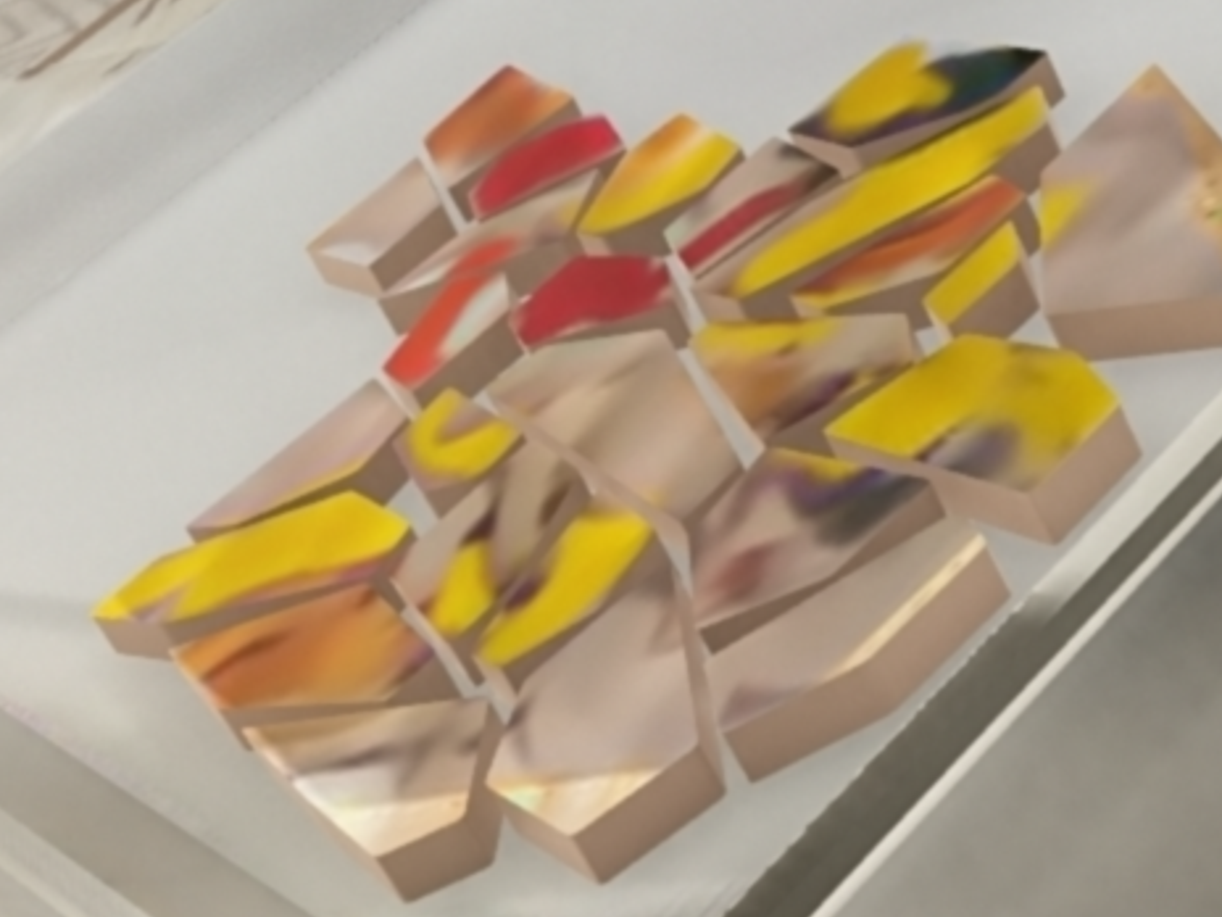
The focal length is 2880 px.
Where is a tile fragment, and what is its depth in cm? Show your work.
Position in the image: (720, 222)
Edges: (674, 251), (811, 155)
Apparent size = sqrt((811 - 674)^2 + (251 - 155)^2) = 167 px
True size: about 1.9 cm
Depth = focal length * true size / apparent size = 2880 * 1.9 / 167 = 32.8 cm
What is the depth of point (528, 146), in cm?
37.6
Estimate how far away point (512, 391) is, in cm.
31.3
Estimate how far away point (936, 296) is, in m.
0.280
